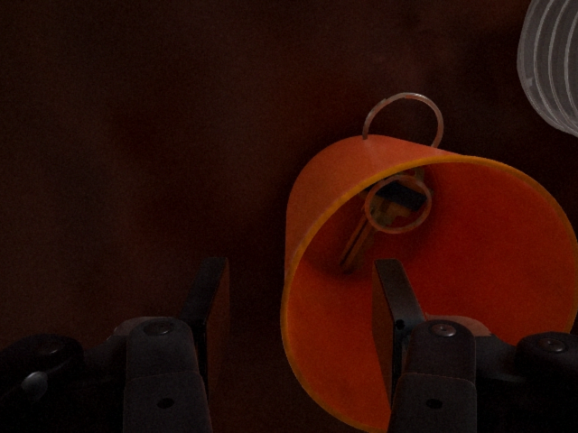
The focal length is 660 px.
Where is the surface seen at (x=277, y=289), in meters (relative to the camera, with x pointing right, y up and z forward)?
(-0.004, -0.027, 0.250)

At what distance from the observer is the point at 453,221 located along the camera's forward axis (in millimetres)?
230

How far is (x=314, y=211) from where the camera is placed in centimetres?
16.6

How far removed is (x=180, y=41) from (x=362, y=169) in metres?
0.088

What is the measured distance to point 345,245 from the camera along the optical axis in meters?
0.246

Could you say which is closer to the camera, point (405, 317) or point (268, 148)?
point (405, 317)

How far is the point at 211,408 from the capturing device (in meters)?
0.263

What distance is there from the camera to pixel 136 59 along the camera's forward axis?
21.8 centimetres

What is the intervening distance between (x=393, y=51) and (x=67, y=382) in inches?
6.27

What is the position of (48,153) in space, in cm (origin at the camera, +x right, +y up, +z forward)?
(-8.1, 2.1, 22.5)

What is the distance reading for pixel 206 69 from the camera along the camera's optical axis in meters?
0.222

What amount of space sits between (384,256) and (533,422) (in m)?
0.136

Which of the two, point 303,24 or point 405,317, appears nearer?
point 405,317

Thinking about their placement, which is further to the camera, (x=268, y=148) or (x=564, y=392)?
(x=268, y=148)

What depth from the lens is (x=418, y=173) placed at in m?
0.217

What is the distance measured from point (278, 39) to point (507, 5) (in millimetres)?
80

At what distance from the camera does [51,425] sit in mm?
116
